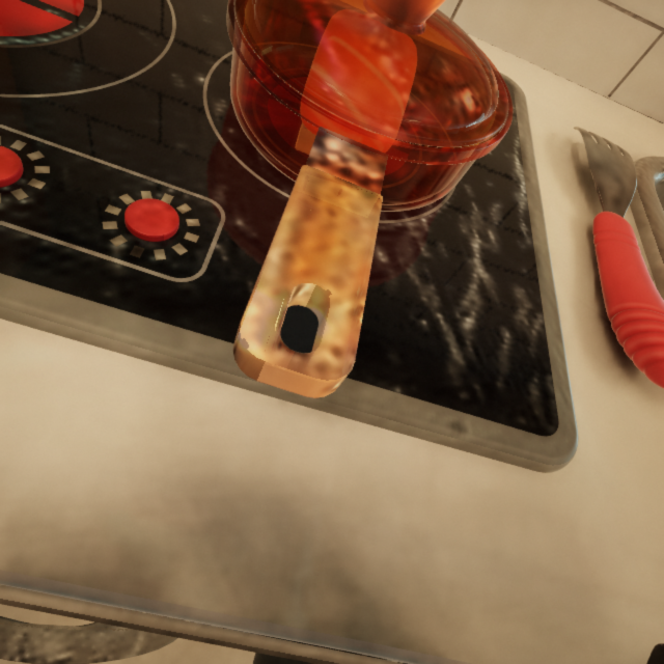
Range to the amber clear pot seen at [325, 280]?
Options: 4.7 cm | 8.9 cm
8.9 cm
Estimate the distance between the camera and the red handled fork seen at [609, 167].
Options: 10.4 cm | 19.2 cm | 35.2 cm
19.2 cm
Compared with the spot at [587, 492], is the spot at [472, 216] closer to the camera?
Options: Yes | No
No
how much further back is the spot at [140, 649] compared to the spot at [191, 418]
Options: 5.3 cm | 9.4 cm
9.4 cm
Can you tell how far the spot at [506, 294] is from the camera?
Options: 9.2 cm | 22.4 cm | 14.3 cm
14.3 cm
Tell me how far into the scene the spot at [89, 253] sits, measured from the camera.
Options: 10.6 cm | 2.8 cm | 6.8 cm | 4.4 cm
10.6 cm
The spot at [5, 183] is how far from the camera?
Options: 10.7 cm | 16.1 cm
10.7 cm
